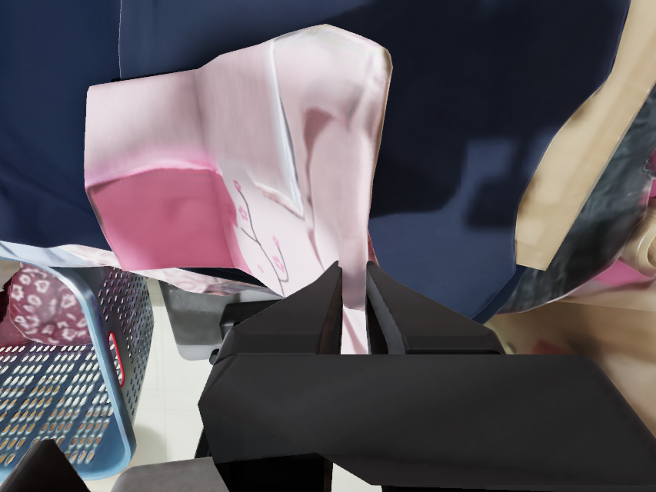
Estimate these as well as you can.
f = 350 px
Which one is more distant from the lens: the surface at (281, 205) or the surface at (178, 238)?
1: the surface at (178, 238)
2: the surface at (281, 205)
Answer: 1
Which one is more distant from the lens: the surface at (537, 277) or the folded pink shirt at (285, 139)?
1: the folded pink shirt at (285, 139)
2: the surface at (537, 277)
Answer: 2
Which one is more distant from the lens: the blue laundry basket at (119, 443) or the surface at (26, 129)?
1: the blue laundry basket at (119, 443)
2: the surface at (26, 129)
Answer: 1
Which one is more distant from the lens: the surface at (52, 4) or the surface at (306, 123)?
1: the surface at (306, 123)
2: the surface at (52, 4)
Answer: 2
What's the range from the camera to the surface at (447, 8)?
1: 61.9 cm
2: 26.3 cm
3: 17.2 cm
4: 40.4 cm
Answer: 2
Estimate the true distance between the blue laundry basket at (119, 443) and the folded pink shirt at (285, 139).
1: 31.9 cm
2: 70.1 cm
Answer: 2
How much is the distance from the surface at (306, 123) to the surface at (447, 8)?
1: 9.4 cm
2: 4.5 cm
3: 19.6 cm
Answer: 3
